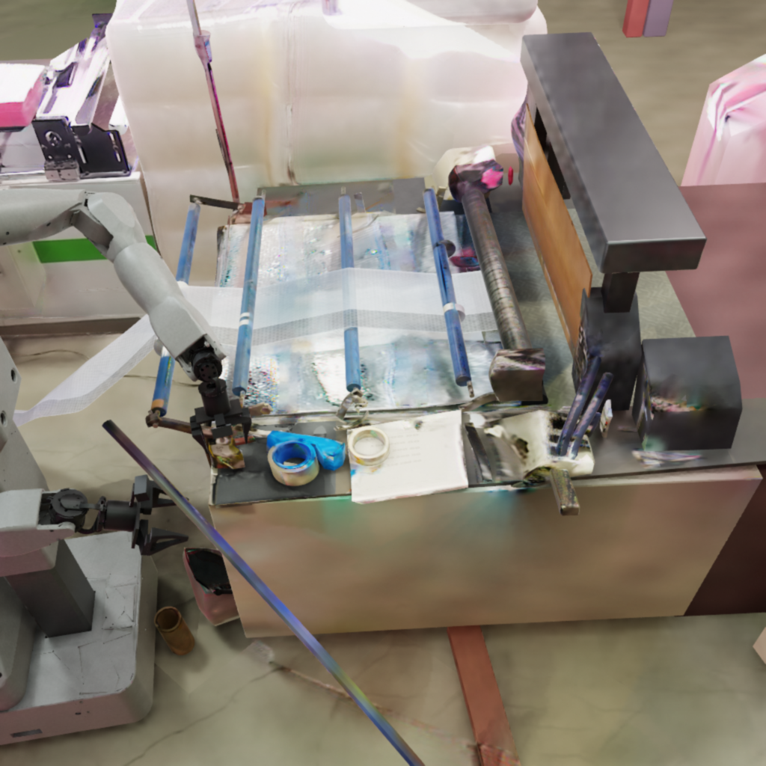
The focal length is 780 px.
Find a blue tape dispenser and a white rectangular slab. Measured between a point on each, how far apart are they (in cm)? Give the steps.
Blue tape dispenser: at (325, 454), depth ≈ 176.9 cm
White rectangular slab: at (421, 471), depth ≈ 178.1 cm
Gap in the image plane ≈ 22.1 cm
Depth gap = 178.1 - 176.9 = 1.2 cm
Straight-line distance = √(gap in the image plane² + depth gap²) = √(22.1² + 1.2²) = 22.1 cm
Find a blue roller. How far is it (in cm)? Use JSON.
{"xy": [241, 384], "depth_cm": 186.2}
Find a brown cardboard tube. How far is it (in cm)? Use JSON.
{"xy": [164, 624], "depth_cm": 228.7}
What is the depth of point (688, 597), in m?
2.181
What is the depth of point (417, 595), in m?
2.101
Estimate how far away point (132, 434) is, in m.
2.917
